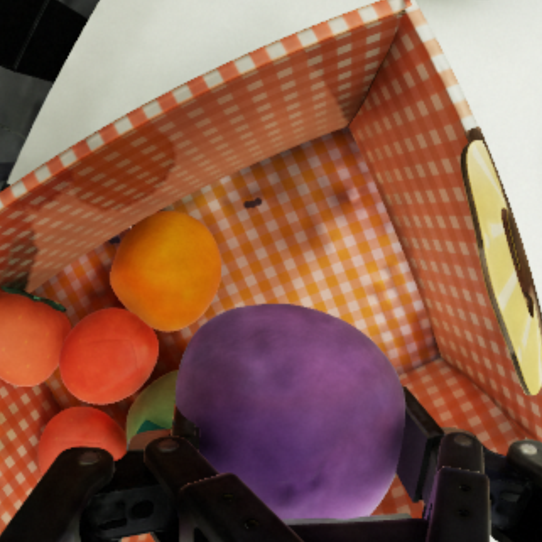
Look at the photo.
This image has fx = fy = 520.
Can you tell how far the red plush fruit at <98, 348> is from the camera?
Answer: around 8.4 inches
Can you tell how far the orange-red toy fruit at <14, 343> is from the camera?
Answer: around 8.4 inches
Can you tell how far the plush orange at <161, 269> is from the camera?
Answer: around 8.2 inches
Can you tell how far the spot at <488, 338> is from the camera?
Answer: around 7.8 inches
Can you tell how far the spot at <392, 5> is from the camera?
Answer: around 5.8 inches
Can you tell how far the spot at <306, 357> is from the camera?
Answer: around 5.2 inches
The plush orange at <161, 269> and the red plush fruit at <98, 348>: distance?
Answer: around 1.8 inches
